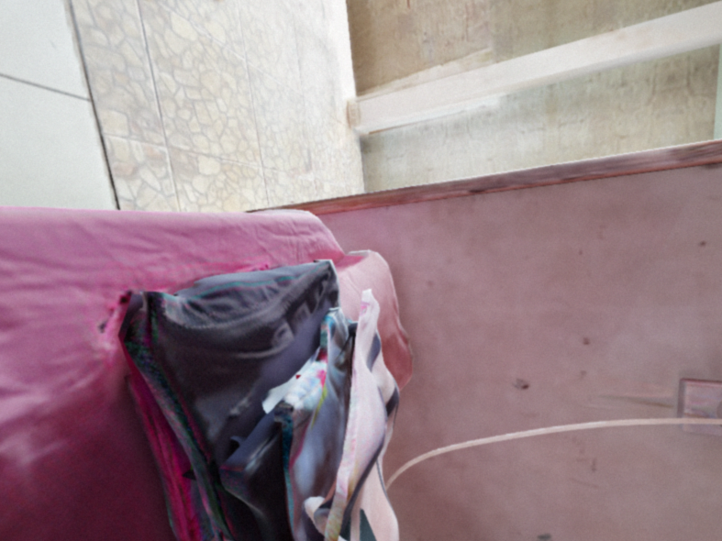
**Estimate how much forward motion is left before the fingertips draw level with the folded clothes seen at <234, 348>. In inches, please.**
~0.4 in

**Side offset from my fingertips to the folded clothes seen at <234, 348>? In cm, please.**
7.0 cm left

